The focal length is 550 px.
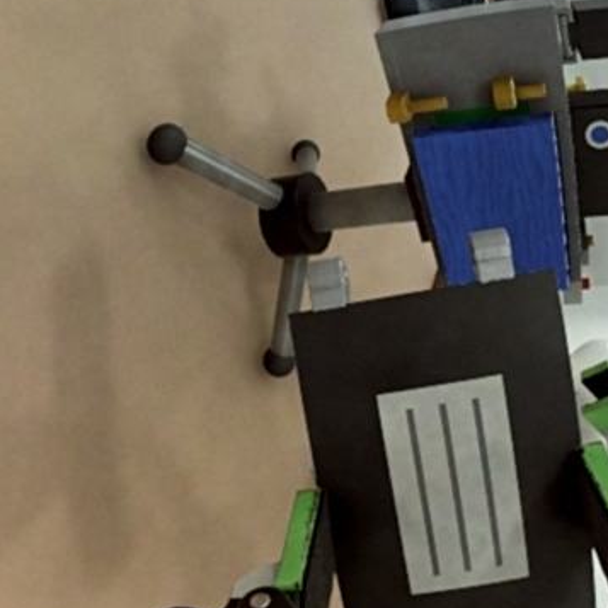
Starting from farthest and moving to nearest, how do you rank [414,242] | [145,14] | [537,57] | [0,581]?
[414,242] > [145,14] > [537,57] > [0,581]

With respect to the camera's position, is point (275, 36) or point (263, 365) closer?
point (263, 365)

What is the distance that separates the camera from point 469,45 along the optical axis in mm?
200

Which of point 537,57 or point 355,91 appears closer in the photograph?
point 537,57

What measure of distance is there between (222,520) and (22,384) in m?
0.15

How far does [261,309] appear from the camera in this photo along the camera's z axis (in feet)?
1.12

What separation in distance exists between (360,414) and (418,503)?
0.03m

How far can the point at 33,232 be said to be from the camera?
0.20 metres

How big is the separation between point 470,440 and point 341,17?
0.46 m

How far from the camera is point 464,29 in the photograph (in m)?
0.20

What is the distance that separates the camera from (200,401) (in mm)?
283

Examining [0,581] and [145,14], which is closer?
[0,581]

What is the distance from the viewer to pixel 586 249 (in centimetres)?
24.5

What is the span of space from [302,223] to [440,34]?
4.91 inches

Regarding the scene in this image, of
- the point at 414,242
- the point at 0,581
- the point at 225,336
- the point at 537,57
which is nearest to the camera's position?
the point at 0,581

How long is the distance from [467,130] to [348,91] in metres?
0.30

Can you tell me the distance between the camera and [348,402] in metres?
0.15

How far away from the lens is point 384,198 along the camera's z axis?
10.83 inches

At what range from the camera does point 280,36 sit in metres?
0.37

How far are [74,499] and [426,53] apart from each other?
0.23 meters

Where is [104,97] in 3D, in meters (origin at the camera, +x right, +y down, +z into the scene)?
(-0.093, -0.092, 0.228)

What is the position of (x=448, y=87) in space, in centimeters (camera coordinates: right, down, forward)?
(6.0, -9.3, 21.5)

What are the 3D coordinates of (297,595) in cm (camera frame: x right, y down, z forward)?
(-0.3, 6.5, 11.2)
